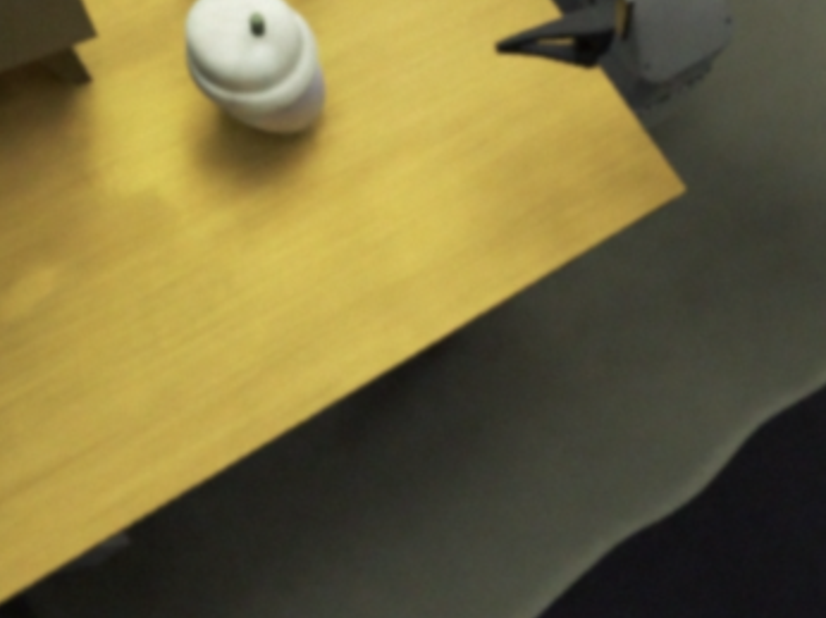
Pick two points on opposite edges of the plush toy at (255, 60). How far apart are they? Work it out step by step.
Actual size ~ 10.6 cm
Opposite edges: (214, 102), (300, 16)
Size in the image = sqrt((300 - 214)**2 + (102 - 16)**2) = 122 px
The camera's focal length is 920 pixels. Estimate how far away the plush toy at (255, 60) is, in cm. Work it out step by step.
Depth = focal length * actual size / size in the image = 920 * 10.6 / 122 = 79.9 cm
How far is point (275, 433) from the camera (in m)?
0.82
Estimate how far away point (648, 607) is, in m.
1.14
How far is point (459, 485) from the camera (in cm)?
155.0
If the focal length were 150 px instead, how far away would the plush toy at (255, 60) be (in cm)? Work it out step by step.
Depth = focal length * actual size / size in the image = 150 * 10.6 / 122 = 13.0 cm
